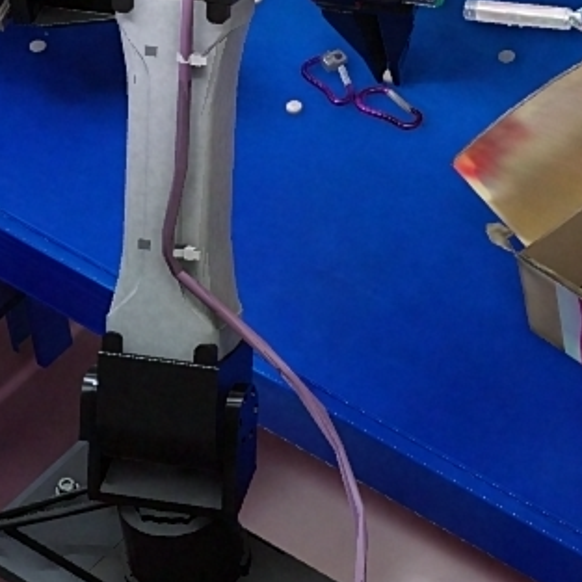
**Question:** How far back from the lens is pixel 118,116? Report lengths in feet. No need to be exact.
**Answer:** Roughly 10 feet.

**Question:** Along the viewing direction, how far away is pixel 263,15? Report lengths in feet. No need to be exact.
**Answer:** Roughly 10 feet.

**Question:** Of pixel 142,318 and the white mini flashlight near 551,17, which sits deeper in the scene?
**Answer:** The white mini flashlight near 551,17.

